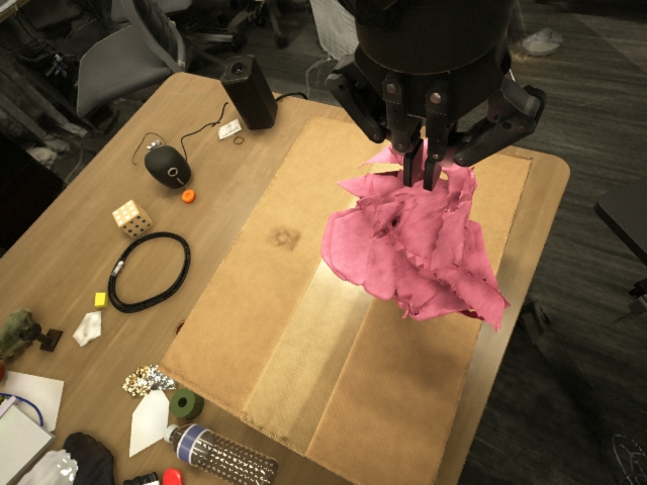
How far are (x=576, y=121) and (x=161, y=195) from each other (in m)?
1.75

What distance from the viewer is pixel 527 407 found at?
3.991ft

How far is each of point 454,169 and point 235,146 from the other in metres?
0.84

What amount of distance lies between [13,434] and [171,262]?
45.5 cm

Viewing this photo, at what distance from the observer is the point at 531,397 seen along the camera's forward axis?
1227 mm

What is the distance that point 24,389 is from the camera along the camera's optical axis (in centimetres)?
82.6

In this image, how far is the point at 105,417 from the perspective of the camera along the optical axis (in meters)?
0.76

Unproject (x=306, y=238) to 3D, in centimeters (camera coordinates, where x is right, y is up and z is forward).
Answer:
(-2.4, 0.5, 53.6)

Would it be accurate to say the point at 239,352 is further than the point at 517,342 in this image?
No

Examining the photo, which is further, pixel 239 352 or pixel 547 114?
pixel 547 114

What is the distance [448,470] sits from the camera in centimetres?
58.7

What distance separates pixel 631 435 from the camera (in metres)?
1.12

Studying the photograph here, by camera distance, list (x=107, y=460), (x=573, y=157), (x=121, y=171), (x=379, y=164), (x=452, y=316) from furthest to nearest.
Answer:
(x=573, y=157) > (x=121, y=171) > (x=107, y=460) > (x=379, y=164) > (x=452, y=316)

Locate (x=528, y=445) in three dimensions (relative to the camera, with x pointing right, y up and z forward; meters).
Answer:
(0.632, -0.626, 1.170)

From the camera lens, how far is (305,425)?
0.42 m

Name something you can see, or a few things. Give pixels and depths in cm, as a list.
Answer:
- cube (125, 215): 93.2 cm
- pink cloth (418, 230): 31.6 cm
- rounded black gadget (173, 178): 96.4 cm
- small water bottle (255, 471): 59.6 cm
- paper (145, 435): 71.7 cm
- tall black speaker (240, 89): 93.4 cm

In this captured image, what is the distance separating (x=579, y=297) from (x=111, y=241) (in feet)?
4.95

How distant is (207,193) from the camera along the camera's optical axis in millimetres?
983
